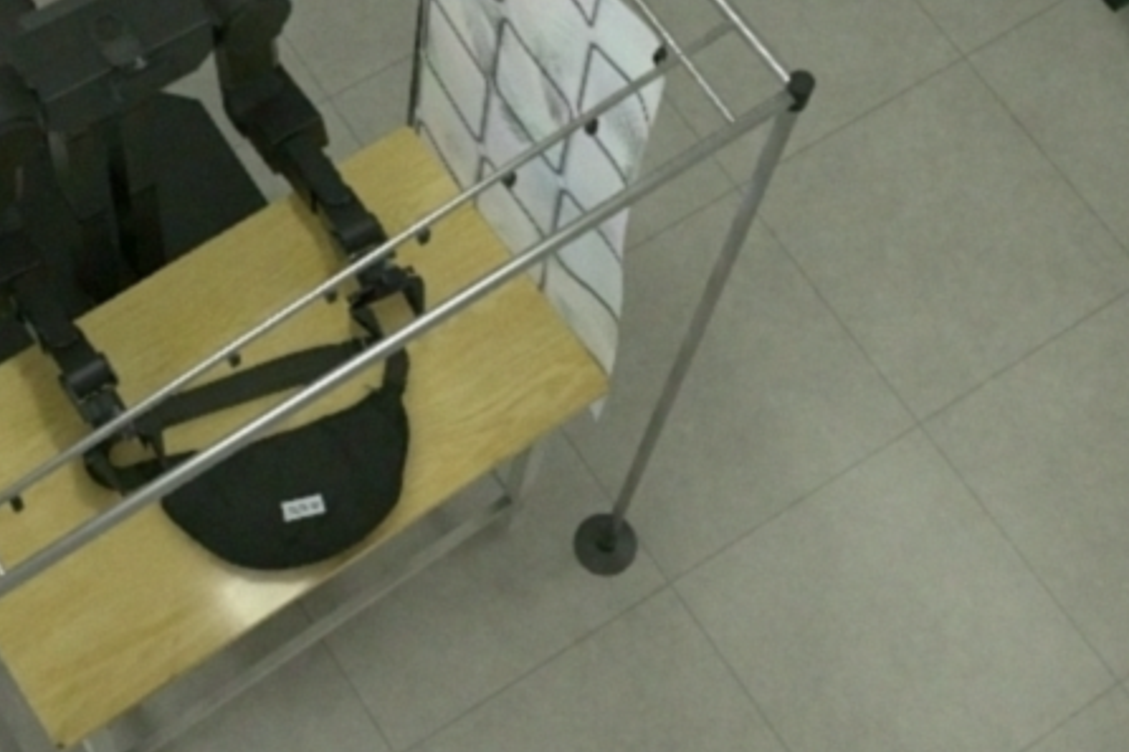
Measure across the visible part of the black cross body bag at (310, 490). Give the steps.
True size: about 34.8 cm
Endpoints: (203, 544), (409, 441)
Apparent size = sqrt((409 - 203)^2 + (544 - 441)^2) = 230 px
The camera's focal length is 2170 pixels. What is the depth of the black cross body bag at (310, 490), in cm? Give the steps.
Depth = focal length * true size / apparent size = 2170 * 34.8 / 230 = 328.3 cm
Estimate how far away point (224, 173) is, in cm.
403.6
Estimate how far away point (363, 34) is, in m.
4.476
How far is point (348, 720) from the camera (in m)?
3.858
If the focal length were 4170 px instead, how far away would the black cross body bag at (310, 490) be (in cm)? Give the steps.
Depth = focal length * true size / apparent size = 4170 * 34.8 / 230 = 630.9 cm
